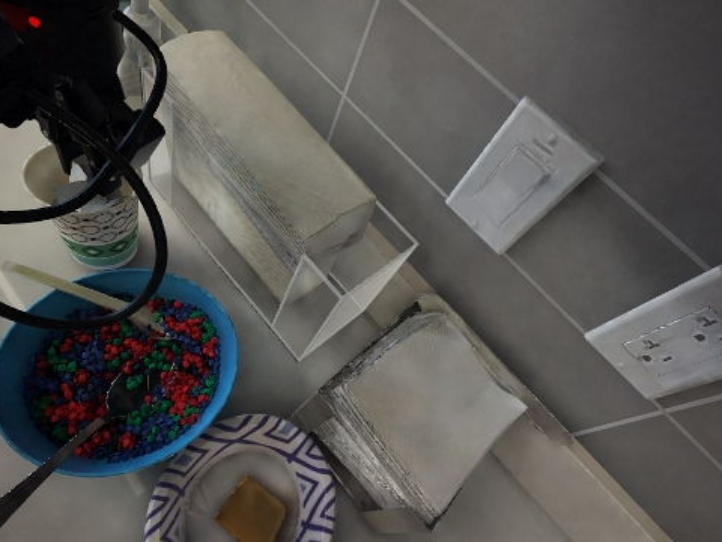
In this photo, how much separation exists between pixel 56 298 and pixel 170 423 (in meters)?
0.14

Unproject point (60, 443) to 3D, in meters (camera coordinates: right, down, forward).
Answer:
(-0.230, 0.132, 0.306)

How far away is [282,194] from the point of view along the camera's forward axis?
1.096 feet

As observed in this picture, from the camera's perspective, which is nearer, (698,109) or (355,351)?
(698,109)

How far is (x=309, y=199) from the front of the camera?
1.096 feet

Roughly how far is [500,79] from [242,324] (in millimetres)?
346

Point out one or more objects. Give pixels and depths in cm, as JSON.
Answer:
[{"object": "blue bowl", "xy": [92, 465], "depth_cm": 29.8}, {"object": "brown square slab", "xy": [250, 506], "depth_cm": 35.0}, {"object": "metal spoon", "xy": [124, 405], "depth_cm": 33.8}, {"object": "clear paper towel dispenser", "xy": [315, 318], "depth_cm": 37.6}]

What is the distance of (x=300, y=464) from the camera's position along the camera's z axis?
0.38 meters

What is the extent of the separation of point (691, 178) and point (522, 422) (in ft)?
0.91

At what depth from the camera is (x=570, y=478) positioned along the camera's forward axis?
0.40 metres

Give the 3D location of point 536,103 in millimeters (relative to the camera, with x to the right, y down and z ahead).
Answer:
(122, -117, 274)

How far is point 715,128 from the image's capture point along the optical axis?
0.729 feet

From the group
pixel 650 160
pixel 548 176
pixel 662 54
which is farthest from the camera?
pixel 548 176

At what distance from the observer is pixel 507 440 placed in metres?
0.44

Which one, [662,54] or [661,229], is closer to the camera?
[662,54]

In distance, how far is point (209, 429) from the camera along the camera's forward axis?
348 mm

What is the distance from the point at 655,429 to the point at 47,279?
525mm

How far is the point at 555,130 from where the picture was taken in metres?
0.27
